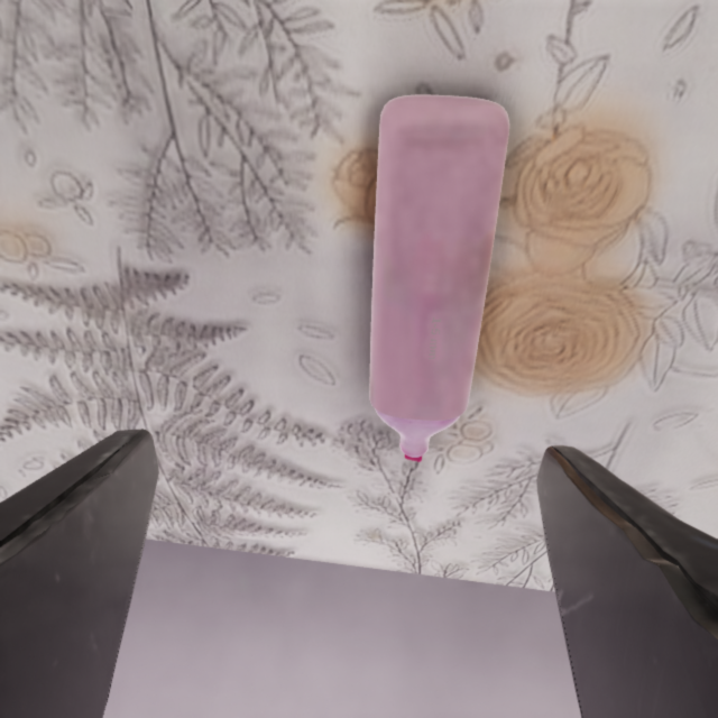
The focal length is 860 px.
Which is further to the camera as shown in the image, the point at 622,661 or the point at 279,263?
the point at 279,263

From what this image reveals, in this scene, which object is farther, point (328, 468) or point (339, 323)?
point (328, 468)

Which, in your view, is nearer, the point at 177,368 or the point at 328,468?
the point at 177,368

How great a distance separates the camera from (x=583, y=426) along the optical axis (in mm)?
222

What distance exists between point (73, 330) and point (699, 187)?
0.476 feet

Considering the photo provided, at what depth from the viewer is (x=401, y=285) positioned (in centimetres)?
17.1

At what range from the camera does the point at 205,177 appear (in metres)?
0.17

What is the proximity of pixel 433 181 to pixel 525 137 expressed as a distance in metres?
0.02

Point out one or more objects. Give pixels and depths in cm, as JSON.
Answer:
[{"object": "pink highlighter pen", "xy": [435, 325], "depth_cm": 17.8}]

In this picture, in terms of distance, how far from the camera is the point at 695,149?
0.16 m

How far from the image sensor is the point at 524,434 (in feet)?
0.74

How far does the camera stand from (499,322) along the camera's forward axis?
0.20 meters

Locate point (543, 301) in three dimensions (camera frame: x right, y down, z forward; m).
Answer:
(0.041, -0.013, 0.191)

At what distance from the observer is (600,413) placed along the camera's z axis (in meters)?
0.22

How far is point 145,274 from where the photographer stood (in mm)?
195

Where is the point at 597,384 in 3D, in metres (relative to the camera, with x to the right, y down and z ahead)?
(0.058, 0.006, 0.209)

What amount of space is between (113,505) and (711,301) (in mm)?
132

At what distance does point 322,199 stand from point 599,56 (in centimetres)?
5.9
